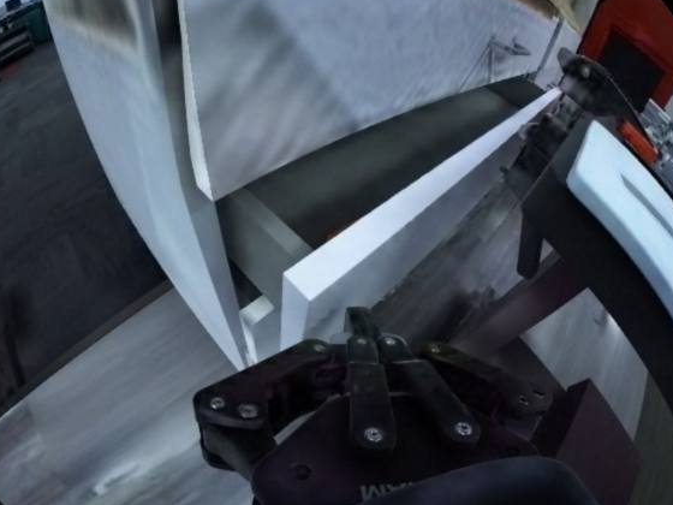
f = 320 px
Query: To aim at pixel (477, 9), where should the TCP go, across and up or down?
1) right: 0.12m, down: 0.24m
2) left: 0.12m, down: 0.24m
3) right: 0.12m, up: 0.24m
4) left: 0.12m, up: 0.24m
Result: 3) right: 0.12m, up: 0.24m
Query: Operator check: pixel (545, 119) left or right of TCP?
1) left
2) right
Result: 2) right
Query: Estimate how much forward motion is left before the fingertips come level with pixel (385, 189).
1) 0.17m
2) 0.33m
Result: 1) 0.17m
